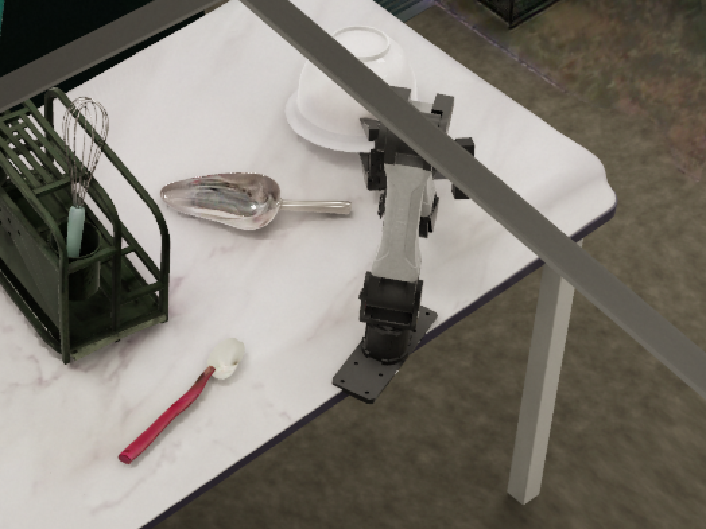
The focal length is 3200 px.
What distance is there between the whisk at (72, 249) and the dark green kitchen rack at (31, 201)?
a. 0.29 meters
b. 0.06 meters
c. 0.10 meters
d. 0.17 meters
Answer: c
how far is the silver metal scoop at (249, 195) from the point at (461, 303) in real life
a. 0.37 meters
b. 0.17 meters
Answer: a
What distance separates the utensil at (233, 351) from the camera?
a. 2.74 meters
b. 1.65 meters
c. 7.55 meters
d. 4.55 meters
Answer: d
